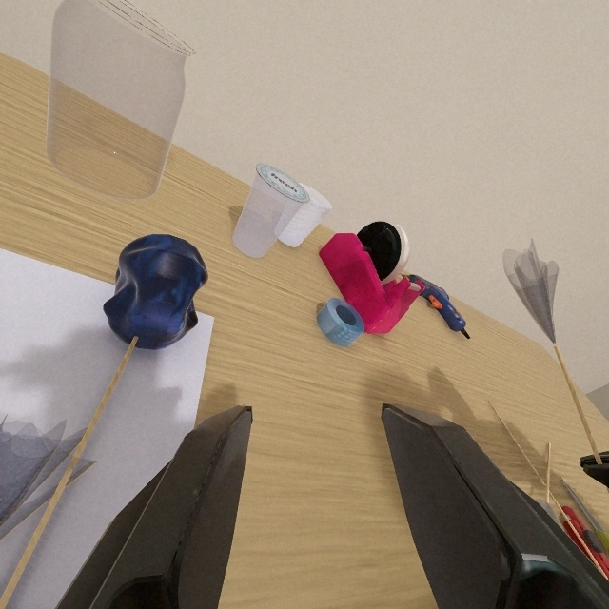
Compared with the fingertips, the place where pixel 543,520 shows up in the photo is lower.
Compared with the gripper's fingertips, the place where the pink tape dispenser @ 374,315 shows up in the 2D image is higher.
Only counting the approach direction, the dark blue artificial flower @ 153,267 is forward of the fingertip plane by 10.3 centimetres.
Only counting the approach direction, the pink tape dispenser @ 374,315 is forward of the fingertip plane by 29.4 centimetres.
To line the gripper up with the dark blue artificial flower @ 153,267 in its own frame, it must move 3.3 centimetres up.
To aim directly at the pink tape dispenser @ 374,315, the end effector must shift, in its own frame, down.
